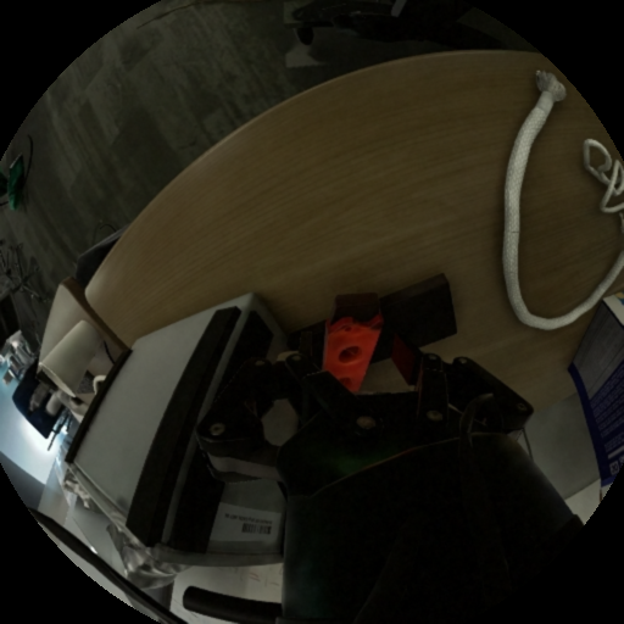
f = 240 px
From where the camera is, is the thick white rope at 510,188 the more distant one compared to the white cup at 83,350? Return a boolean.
False
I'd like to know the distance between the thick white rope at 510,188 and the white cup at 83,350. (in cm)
54.5
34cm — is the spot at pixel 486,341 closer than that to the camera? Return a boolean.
True
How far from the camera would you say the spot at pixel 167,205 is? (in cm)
15.7
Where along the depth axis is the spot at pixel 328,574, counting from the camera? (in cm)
2.2
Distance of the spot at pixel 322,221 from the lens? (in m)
0.161
